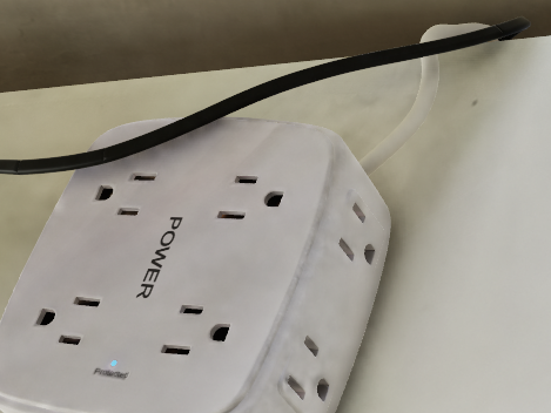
From the camera, how far is pixel 107,378? Tell me briefly. Answer: Roughly 0.413 m.
How far away does pixel 113,399 sit from the point where this was shot? Tell me briefly. Answer: 0.408 m or so.
Next, the distance between pixel 210,207 and pixel 228,263. Tell me briefly. Answer: My estimate is 0.024 m.
I'd like the distance from the camera to pixel 210,207. Tell me briefly. Answer: Approximately 0.434 m.
